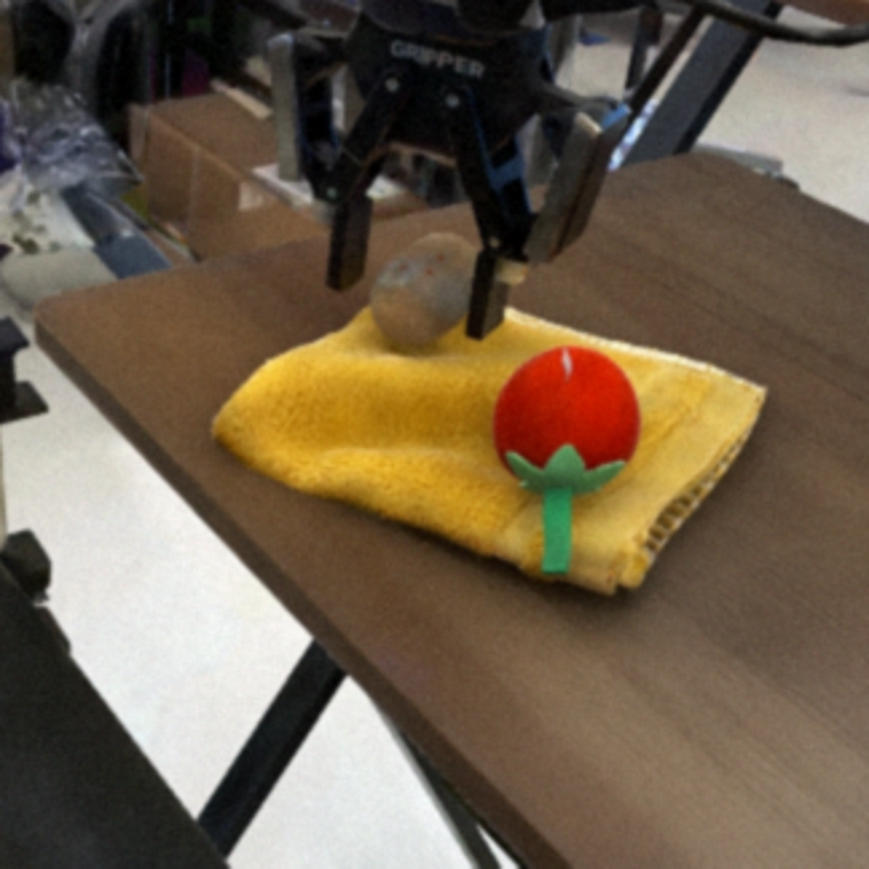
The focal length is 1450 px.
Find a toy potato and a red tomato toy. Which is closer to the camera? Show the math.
Toy potato: at (422, 309), depth ≈ 58.6 cm
Red tomato toy: at (567, 443), depth ≈ 49.3 cm
Comparison: 49.3 < 58.6
Closer to the camera: red tomato toy
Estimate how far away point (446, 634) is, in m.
0.479
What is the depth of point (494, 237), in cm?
55.4
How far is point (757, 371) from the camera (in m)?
0.646
